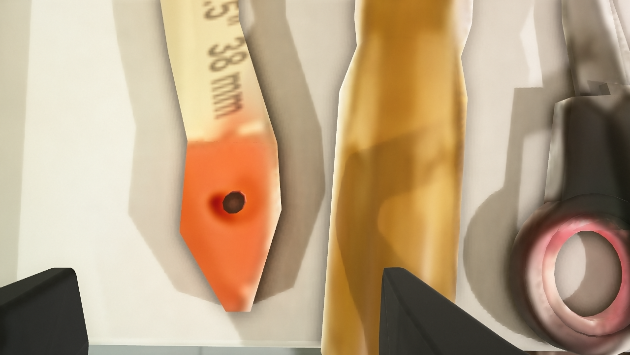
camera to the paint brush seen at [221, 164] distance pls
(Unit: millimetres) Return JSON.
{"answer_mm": 144}

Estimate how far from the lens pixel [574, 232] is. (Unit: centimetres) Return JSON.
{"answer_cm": 15.6}

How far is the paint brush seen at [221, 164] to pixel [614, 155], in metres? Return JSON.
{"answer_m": 0.092}

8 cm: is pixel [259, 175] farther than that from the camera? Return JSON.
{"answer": true}

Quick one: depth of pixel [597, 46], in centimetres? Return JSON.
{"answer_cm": 16.5}

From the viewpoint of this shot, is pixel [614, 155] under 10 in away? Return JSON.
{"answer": true}

